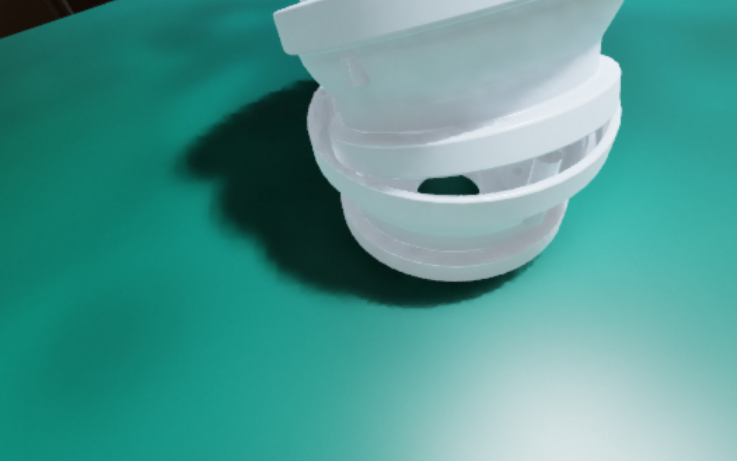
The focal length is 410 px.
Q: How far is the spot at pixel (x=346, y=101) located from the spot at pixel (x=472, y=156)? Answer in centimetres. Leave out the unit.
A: 2.3
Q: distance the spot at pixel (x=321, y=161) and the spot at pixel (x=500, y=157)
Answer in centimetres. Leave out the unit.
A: 3.3
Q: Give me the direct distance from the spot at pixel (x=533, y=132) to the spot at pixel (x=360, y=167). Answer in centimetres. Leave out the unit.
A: 2.7
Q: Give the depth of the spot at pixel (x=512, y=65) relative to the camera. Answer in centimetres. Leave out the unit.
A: 5.5
